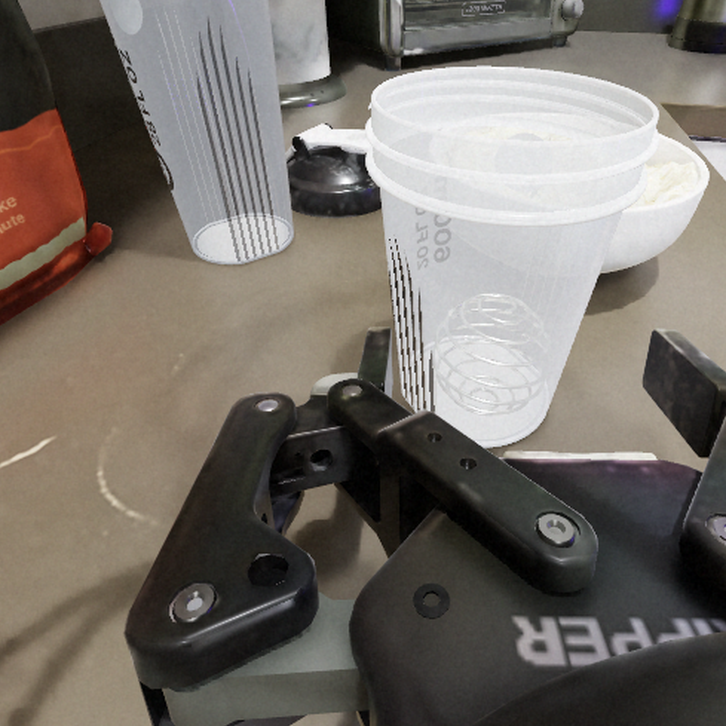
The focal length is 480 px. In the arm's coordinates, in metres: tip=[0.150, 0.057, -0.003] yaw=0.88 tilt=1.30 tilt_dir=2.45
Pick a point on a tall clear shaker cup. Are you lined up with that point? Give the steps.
Tall clear shaker cup: at (230, 158)
Where the gripper would land if lowered vertically: (499, 404)
Offset right in the image ≈ -0.141 m
Offset up in the image ≈ 0.139 m
Image right, in the arm's axes = (cos(yaw), sin(yaw)) = (cos(0.88), sin(0.88)) = (0.637, 0.771)
Image up, in the arm's axes = (-sin(yaw), cos(yaw)) = (-0.771, 0.637)
Move = offset right × image right + offset up × image up = -0.141 × (0.637, 0.771) + 0.139 × (-0.771, 0.637) = (-0.197, -0.020) m
Goal = tip + move = (0.150, 0.057) + (-0.197, -0.020) = (-0.047, 0.037) m
Distance to move = √((-0.197)² + (-0.020)²) = 0.198 m
Lined up (within 0.02 m)? 0.198 ≥ 0.02, so no
